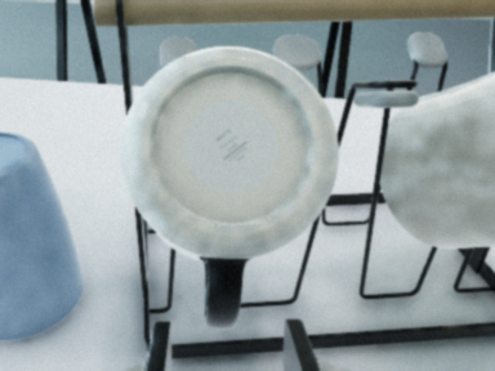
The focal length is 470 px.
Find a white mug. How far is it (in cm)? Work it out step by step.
Position in the image: (227, 192)
Endpoints: (174, 60), (284, 246)
Apparent span = √((284 − 174)² + (246 − 60)²) = 216 px
Real span ≈ 8.4 cm
Depth = focal length × real span / apparent span = 470 × 8.4 / 216 = 18.3 cm
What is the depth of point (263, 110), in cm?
18.7
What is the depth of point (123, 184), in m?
0.42
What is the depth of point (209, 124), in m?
0.19
